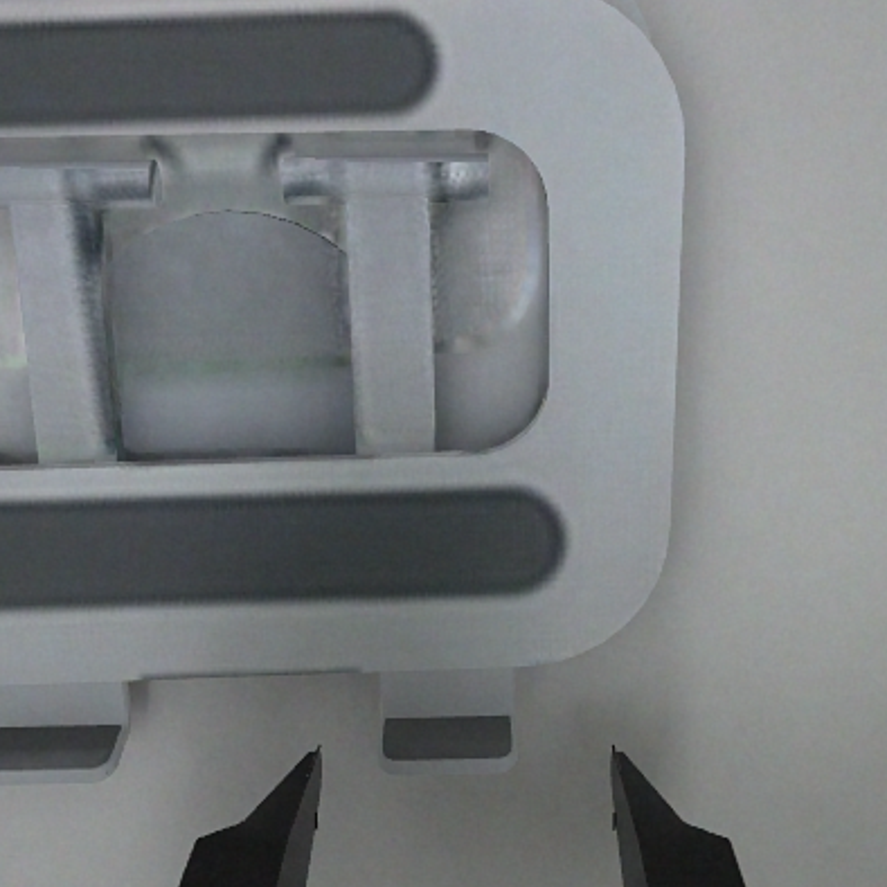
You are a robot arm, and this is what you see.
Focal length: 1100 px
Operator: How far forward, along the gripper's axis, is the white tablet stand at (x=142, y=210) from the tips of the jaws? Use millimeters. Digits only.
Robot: 27
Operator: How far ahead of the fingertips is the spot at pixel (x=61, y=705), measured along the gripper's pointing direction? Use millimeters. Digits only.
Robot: 14
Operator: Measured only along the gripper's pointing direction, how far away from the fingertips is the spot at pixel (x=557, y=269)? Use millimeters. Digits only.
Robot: 16
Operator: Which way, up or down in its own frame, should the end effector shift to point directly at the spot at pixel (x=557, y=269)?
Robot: up
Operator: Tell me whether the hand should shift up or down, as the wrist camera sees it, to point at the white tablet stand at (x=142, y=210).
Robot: up
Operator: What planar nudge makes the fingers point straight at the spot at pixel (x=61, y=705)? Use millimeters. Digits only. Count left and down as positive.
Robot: [73, -1]
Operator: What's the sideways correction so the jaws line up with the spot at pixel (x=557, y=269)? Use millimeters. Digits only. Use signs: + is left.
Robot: -15
